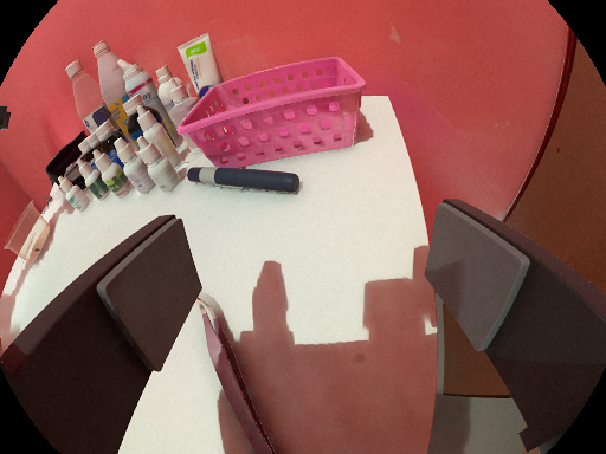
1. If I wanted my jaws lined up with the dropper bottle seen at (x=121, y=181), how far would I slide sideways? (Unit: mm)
227 mm to the left
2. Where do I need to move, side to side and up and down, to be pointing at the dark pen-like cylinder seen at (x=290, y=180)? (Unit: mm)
11 mm to the left; 2 mm up
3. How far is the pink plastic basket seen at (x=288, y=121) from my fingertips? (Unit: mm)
128 mm
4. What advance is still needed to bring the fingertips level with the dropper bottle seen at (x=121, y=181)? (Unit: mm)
167 mm
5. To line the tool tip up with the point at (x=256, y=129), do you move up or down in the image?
Up
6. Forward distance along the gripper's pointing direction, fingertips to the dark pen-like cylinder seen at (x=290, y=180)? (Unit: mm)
96 mm
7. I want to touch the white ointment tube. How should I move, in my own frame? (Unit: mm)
115 mm to the left; 121 mm up; 215 mm forward
